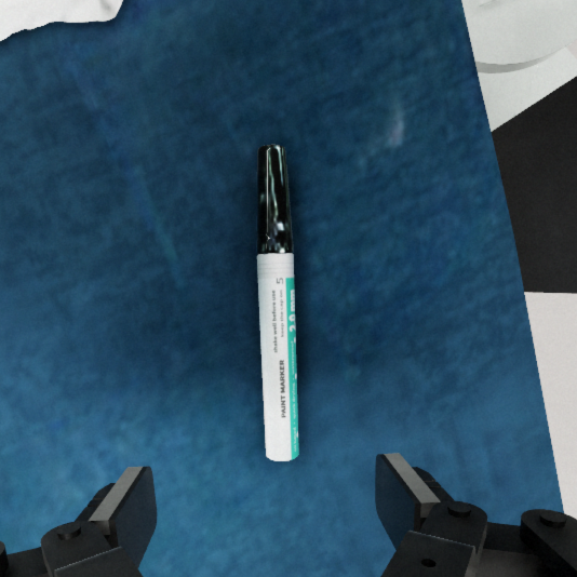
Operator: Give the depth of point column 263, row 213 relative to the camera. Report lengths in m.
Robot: Maybe 0.204 m.
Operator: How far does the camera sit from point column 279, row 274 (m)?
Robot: The camera is 0.202 m from point column 279, row 274.
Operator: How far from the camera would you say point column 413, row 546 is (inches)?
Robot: Roughly 2.9 in.
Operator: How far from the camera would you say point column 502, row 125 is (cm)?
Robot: It's 41.1 cm away.
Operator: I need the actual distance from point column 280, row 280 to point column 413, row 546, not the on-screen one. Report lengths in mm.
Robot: My estimate is 139 mm.
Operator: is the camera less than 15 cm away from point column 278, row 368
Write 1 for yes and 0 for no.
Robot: 0
